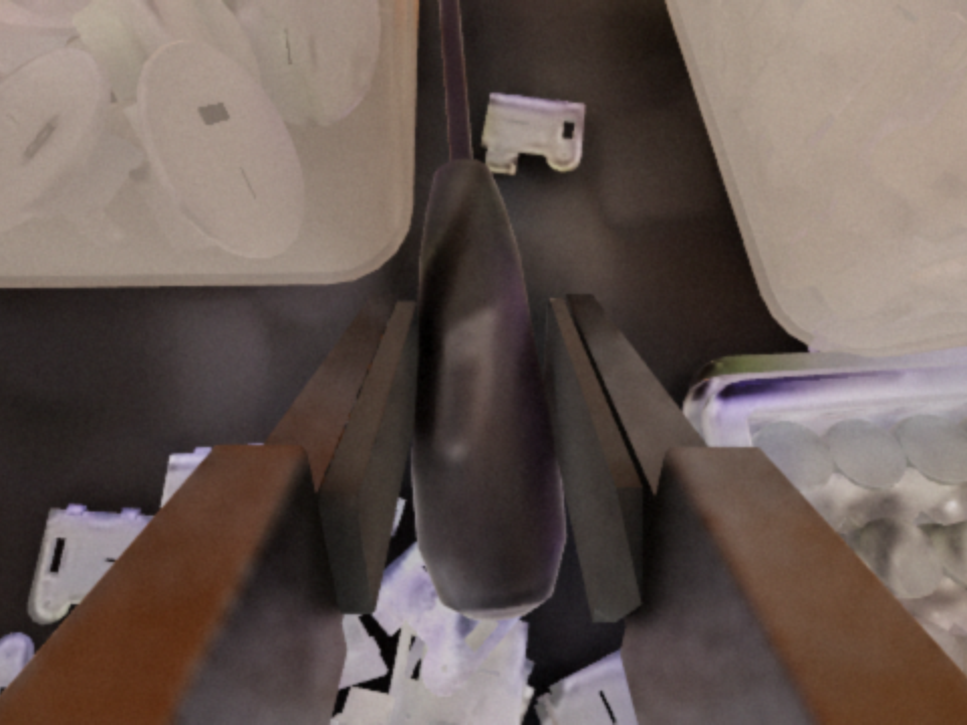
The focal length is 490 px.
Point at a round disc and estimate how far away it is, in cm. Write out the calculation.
Location: (917, 448)
Edge pixels: (932, 415), (936, 483)
Apparent size = sqrt((936 - 932)**2 + (483 - 415)**2) = 68 px
Real size ~ 1.1 cm
Depth = focal length * real size / apparent size = 490 * 1.1 / 68 = 7.9 cm
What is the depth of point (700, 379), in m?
0.084
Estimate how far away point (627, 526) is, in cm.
3.7
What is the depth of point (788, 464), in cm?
7.6
